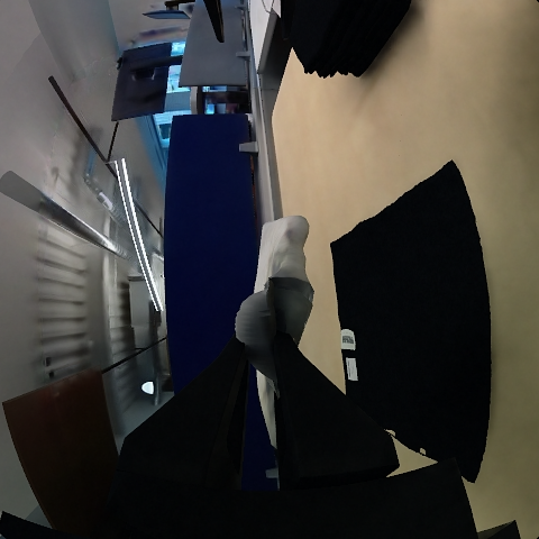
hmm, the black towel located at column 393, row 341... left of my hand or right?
Right.
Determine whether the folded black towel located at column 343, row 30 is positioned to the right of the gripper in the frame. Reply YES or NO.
YES.
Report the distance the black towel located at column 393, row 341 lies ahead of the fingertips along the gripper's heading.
123 mm.
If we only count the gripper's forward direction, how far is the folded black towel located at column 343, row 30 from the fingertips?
242 mm.
